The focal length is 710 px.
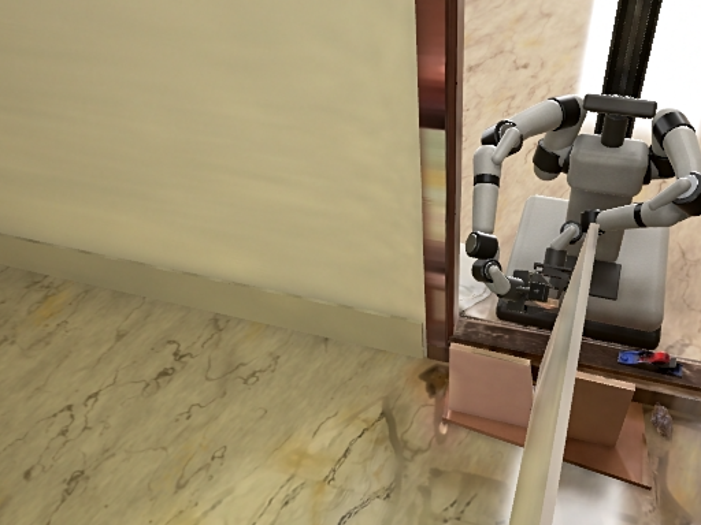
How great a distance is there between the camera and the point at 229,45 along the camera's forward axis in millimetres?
1601

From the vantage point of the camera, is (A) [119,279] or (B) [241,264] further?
(A) [119,279]

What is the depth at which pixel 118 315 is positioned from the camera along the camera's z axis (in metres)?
2.44

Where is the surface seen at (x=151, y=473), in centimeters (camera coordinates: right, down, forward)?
(-55.7, 59.3, 200.3)

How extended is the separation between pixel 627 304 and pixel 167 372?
1415 millimetres

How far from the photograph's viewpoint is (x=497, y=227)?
2.56m

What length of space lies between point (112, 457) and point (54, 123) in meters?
0.96

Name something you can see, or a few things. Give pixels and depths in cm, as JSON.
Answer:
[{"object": "large flat board", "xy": [541, 435], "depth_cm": 143.0}]

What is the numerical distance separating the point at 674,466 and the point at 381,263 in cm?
96.0

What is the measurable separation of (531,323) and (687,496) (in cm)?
63.8

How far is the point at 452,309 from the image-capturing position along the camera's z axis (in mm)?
2038

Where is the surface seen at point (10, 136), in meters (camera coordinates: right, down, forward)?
(-0.995, -0.371, 2.117)

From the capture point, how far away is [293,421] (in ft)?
6.80

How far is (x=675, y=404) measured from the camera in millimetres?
1946

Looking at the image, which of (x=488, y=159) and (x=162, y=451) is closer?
(x=488, y=159)

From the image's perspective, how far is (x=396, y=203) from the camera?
69.50 inches

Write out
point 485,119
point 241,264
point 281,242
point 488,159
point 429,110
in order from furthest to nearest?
point 485,119 > point 241,264 > point 281,242 > point 488,159 > point 429,110

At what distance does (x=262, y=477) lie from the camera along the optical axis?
6.423 feet
